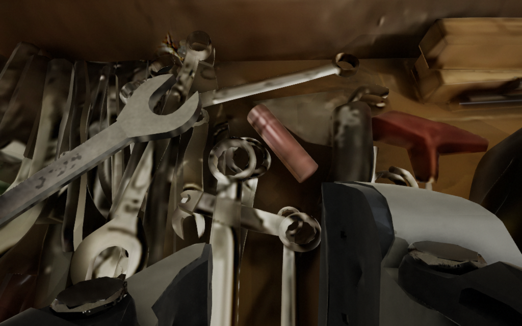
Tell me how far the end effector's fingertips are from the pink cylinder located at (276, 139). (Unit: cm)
11.8
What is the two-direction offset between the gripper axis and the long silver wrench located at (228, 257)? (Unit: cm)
left by 1.8, down by 2.1
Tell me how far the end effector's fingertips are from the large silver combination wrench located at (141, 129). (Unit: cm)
12.7
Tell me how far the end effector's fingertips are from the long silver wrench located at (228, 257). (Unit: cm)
6.7
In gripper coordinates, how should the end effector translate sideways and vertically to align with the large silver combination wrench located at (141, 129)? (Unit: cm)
left by 7.7, up by 5.3
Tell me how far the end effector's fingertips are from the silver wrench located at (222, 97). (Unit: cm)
16.5
